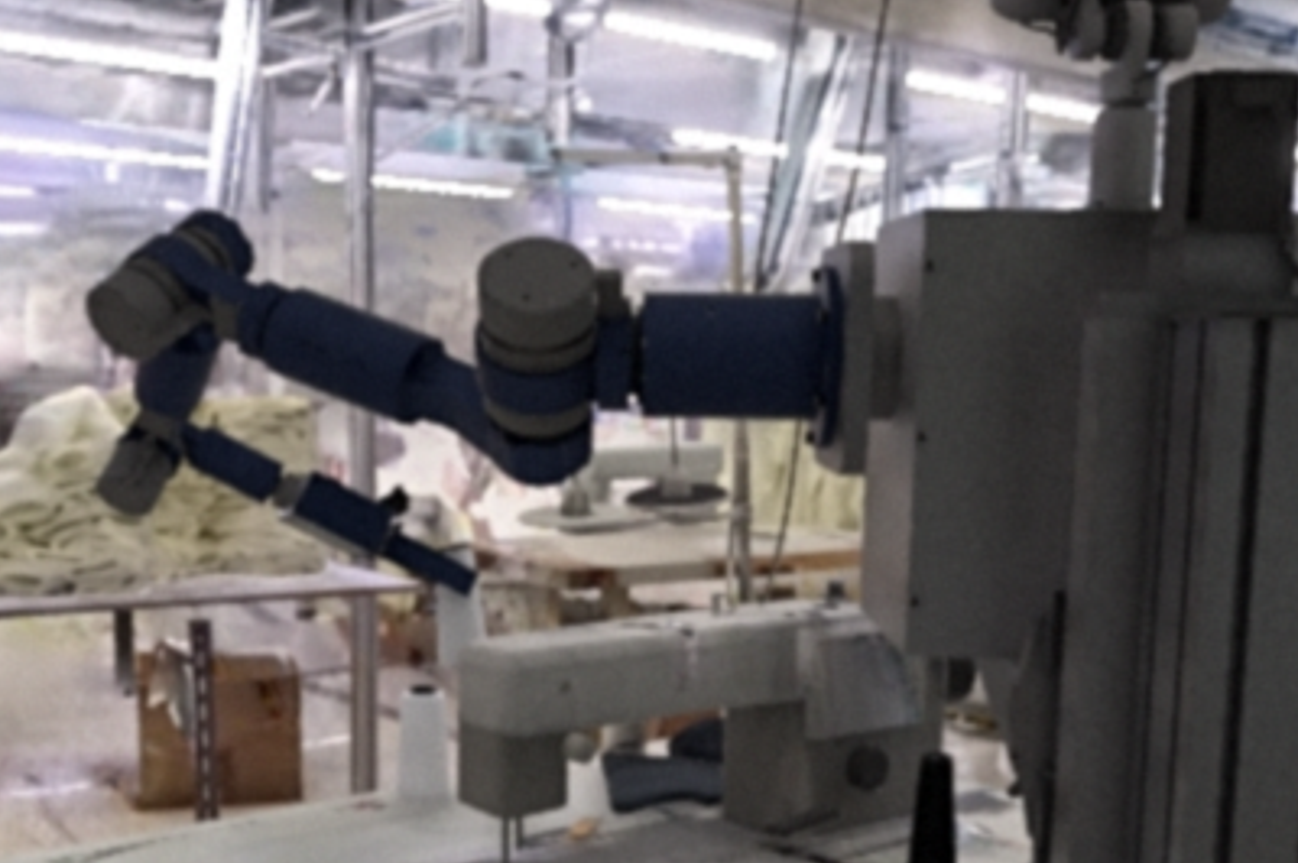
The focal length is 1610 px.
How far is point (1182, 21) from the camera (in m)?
0.99
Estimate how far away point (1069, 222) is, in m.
0.93
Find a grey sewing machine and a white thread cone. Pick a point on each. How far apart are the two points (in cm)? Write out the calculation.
Grey sewing machine: at (799, 751), depth ~ 151.4 cm
White thread cone: at (433, 738), depth ~ 164.1 cm
Offset in the image plane ~ 35.6 cm
Depth offset = 164.1 - 151.4 = 12.7 cm
Total distance = sqrt(offset in the image plane**2 + depth offset**2) = sqrt(35.6**2 + 12.7**2) = 37.8 cm
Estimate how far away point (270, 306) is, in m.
1.16
